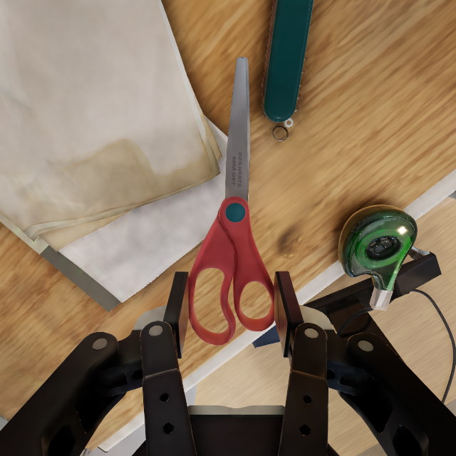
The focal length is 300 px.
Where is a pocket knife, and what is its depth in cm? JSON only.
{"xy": [286, 88], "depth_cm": 17.9}
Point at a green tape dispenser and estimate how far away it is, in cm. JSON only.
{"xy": [379, 250], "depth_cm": 21.4}
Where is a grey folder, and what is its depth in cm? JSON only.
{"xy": [84, 284], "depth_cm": 23.2}
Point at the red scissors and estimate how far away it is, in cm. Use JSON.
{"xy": [236, 256], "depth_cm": 14.8}
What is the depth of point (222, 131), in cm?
20.2
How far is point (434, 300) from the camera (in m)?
1.078
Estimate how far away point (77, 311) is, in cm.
24.8
